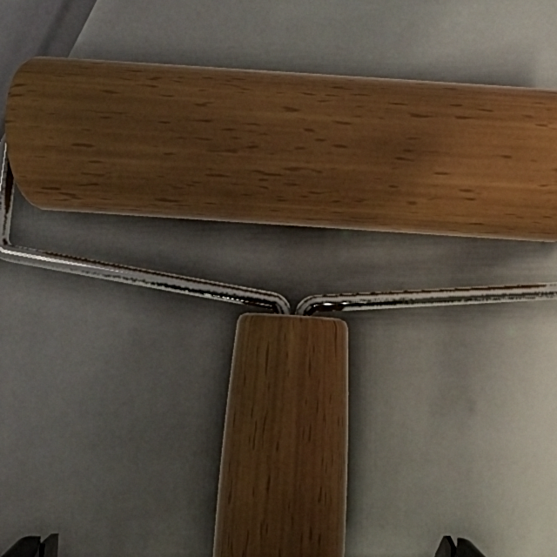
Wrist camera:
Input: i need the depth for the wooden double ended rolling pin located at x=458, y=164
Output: roughly 9.4 cm
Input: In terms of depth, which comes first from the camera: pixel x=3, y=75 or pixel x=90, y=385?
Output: pixel x=90, y=385
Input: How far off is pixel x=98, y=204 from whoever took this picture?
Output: roughly 10.2 cm
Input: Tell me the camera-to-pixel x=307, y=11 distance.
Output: roughly 12.5 cm
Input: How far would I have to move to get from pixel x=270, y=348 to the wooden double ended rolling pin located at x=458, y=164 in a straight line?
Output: roughly 4.5 cm
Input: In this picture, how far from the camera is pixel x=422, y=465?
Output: roughly 11.7 cm
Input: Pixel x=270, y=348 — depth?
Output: roughly 9.4 cm
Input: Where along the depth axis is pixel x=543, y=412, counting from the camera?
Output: roughly 11.8 cm
